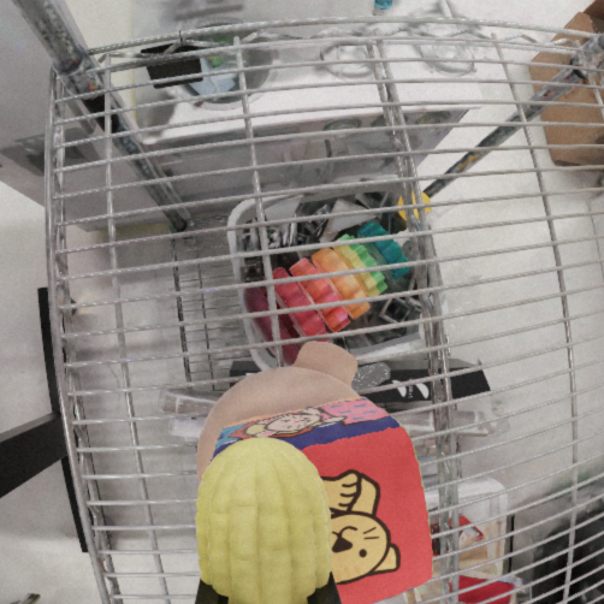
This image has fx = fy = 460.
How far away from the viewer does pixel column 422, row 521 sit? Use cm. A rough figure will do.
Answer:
Pixel column 422, row 521 sits 17 cm from the camera.
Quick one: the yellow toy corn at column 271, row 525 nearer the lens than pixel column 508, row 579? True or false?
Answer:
true
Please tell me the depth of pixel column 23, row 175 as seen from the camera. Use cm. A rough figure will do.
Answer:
Relative to the camera, pixel column 23, row 175 sits at a depth of 59 cm.
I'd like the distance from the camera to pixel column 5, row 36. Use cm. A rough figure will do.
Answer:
The camera's distance to pixel column 5, row 36 comes out to 28 cm.
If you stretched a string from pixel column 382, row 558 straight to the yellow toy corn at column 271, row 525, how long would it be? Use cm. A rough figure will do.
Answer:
As the crow flies, pixel column 382, row 558 to the yellow toy corn at column 271, row 525 is 10 cm.
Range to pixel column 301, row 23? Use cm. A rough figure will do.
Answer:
Pixel column 301, row 23 sits 31 cm from the camera.
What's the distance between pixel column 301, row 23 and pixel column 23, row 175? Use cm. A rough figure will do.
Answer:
Going straight from pixel column 301, row 23 to pixel column 23, row 175 covers 51 cm.
